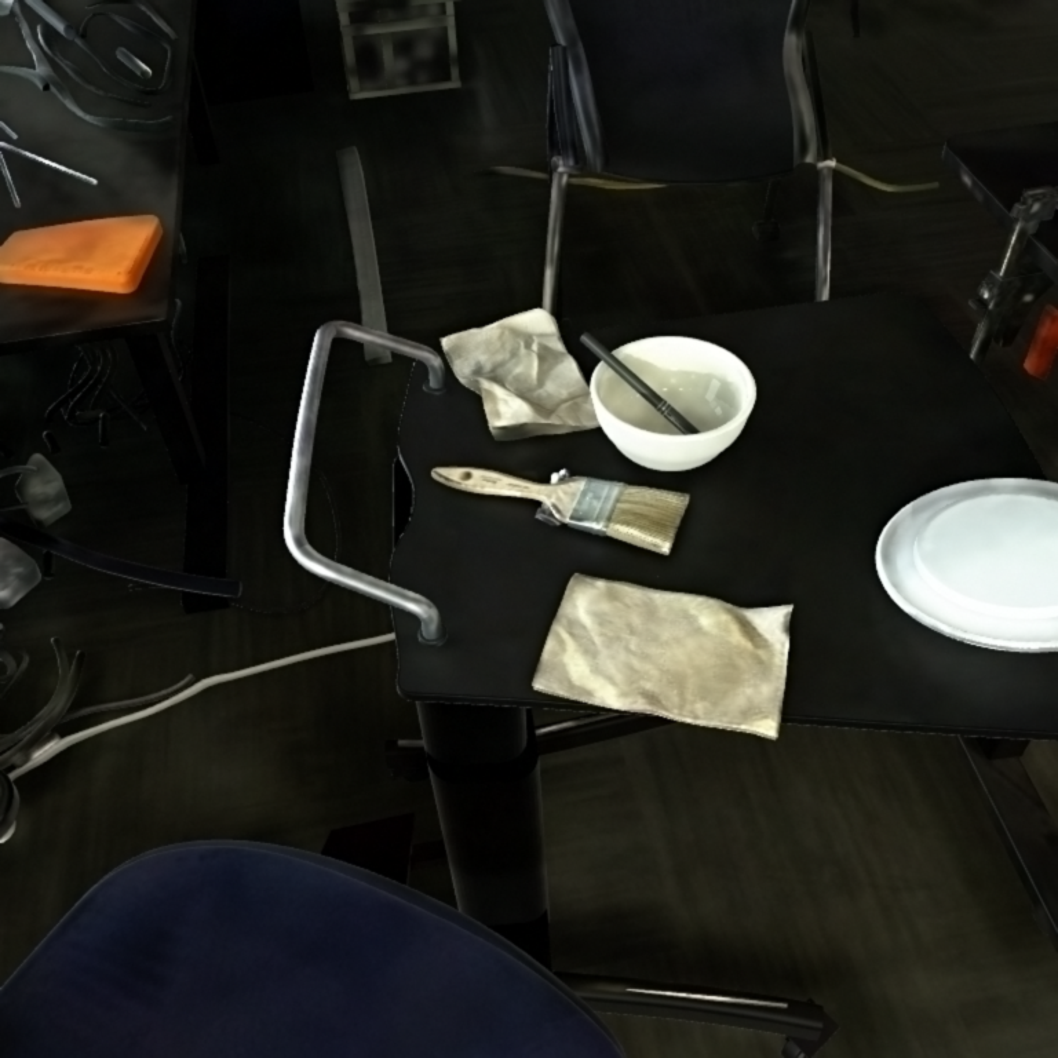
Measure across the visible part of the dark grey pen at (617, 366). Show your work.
Actual size ~ 8.4 cm
Endpoints: (582, 335), (659, 403)
Size in the image = sqrt((659 - 582)**2 + (403 - 335)**2) = 103 px
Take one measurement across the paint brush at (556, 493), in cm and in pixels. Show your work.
Actual size ~ 19.1 cm
Endpoints: (457, 467), (678, 525)
Size in the image = sqrt((678 - 457)**2 + (525 - 467)**2) = 228 px
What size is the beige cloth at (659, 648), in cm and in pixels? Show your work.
Actual size ~ 16.8 cm
Endpoints: (551, 627), (786, 673)
Size in the image = sqrt((786 - 551)**2 + (673 - 627)**2) = 239 px
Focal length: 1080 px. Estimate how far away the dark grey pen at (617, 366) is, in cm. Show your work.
Distance = focal length * actual size / size in the image = 1080 * 8.4 / 103 = 88.1 cm
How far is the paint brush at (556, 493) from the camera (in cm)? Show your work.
Distance = focal length * actual size / size in the image = 1080 * 19.1 / 228 = 90.5 cm
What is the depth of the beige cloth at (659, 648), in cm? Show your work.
Distance = focal length * actual size / size in the image = 1080 * 16.8 / 239 = 75.9 cm
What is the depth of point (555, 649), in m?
0.772
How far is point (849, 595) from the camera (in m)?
0.805
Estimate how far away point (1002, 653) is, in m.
0.765
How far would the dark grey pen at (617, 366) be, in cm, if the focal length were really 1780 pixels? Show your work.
Distance = focal length * actual size / size in the image = 1780 * 8.4 / 103 = 145.2 cm
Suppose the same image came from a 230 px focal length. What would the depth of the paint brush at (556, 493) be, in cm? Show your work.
Distance = focal length * actual size / size in the image = 230 * 19.1 / 228 = 19.3 cm
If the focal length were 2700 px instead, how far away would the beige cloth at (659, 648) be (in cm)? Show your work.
Distance = focal length * actual size / size in the image = 2700 * 16.8 / 239 = 189.8 cm
